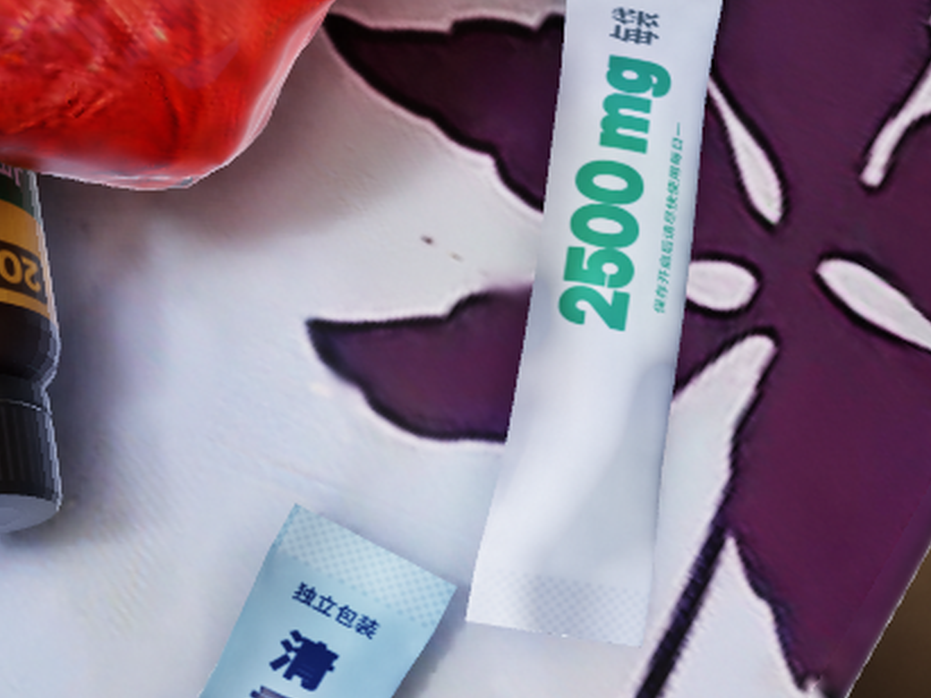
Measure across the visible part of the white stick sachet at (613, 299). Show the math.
Real size ≈ 2.1 cm
Endpoints: (532, 288), (683, 310)
Size in pixels = √((683 − 532)² + (310 − 288)²) = 153 px
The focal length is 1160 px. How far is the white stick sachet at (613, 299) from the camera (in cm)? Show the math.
Depth = focal length × real size ÷ size in pixels = 1160 × 2.1 ÷ 153 = 15.9 cm
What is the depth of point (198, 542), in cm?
15.5
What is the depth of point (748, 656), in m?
0.152
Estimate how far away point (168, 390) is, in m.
0.159
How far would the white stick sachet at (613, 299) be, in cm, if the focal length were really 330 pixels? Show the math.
Depth = focal length × real size ÷ size in pixels = 330 × 2.1 ÷ 153 = 4.5 cm
